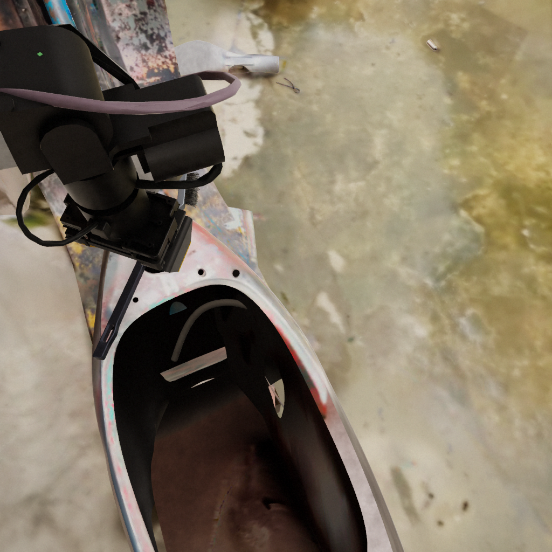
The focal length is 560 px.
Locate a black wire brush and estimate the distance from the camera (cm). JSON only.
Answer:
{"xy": [115, 319], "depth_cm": 60.5}

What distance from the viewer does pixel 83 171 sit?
14.85 inches

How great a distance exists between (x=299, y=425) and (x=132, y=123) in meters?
0.472

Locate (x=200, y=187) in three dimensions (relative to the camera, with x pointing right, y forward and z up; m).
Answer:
(-0.166, 1.239, 0.196)

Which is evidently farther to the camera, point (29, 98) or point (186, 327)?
point (186, 327)

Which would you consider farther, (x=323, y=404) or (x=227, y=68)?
(x=227, y=68)

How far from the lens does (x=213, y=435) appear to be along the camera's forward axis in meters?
0.888

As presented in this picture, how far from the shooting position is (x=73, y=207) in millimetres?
512

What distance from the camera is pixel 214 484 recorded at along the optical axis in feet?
2.675

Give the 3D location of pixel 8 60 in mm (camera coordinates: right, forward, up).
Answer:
(-161, 337, 130)

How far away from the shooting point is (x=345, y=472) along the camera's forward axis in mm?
652

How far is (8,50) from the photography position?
13.39 inches

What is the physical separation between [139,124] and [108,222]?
4.18 inches

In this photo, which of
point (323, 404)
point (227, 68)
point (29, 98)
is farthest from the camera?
point (227, 68)

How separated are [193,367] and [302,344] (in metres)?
0.335

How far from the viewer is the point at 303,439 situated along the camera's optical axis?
28.64 inches

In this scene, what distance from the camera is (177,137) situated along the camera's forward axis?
1.355 ft

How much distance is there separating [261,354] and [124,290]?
238mm
